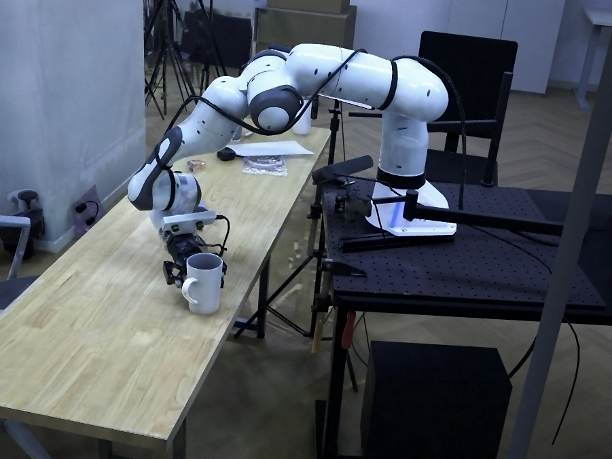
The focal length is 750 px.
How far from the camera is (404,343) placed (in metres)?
2.246

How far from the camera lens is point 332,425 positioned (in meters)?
2.132

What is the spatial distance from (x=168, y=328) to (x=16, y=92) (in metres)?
1.812

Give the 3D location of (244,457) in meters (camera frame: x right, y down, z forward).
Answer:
(-0.191, 0.705, 2.327)

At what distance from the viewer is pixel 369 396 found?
218.7 centimetres

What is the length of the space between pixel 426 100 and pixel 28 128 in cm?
210.8

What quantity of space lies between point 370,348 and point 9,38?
1939mm

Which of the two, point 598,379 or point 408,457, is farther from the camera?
point 598,379

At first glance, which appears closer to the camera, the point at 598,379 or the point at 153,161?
the point at 153,161

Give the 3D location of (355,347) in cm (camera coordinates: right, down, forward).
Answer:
(19.1, 45.6, 290.2)

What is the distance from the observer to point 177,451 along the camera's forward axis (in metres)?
2.120

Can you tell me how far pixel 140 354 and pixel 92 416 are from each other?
0.702ft

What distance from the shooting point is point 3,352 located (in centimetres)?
160.5

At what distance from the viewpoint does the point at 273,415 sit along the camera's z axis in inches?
98.91

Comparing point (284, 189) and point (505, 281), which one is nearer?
point (505, 281)

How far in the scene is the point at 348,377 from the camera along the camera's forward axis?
2.730m

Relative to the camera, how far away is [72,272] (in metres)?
1.923
